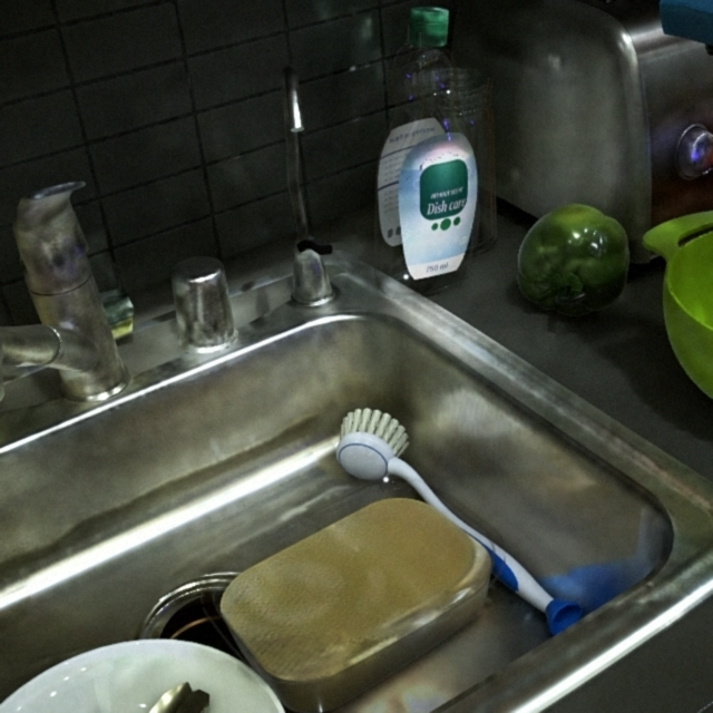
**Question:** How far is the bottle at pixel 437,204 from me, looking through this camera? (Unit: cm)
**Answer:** The depth is 83.3 centimetres.

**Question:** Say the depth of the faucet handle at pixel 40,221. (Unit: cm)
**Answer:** I'd estimate 69.1 centimetres.

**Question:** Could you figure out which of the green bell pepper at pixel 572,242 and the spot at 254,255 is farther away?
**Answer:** The spot at 254,255 is more distant.

